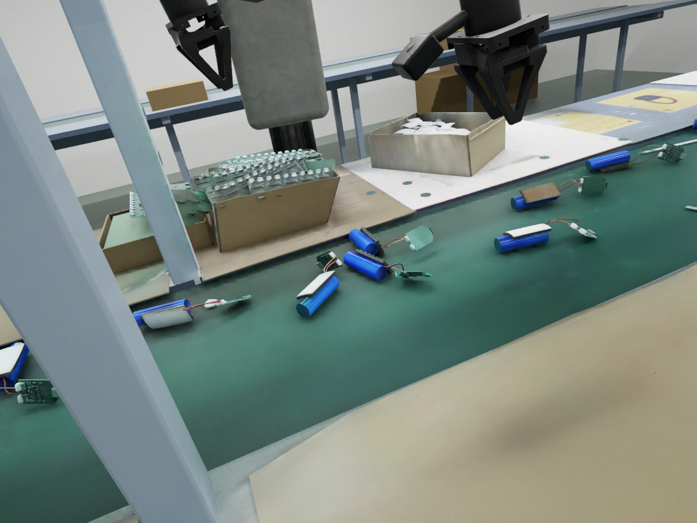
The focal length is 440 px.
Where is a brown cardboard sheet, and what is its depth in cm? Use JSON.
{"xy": [212, 262], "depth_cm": 65.3}
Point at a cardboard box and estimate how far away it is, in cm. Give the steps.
Position in the image: (301, 214)
Endpoints: (213, 228), (335, 194)
Size in the image = √((335 - 213)² + (228 - 194)²) = 127 px
Real size ≈ 19.3 cm
Distance from the camera = focal length × real size / size in the image = 440 × 19.3 / 127 = 66.9 cm
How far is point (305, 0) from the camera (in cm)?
80.5
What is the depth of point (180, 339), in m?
0.517
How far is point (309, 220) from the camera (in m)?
0.702
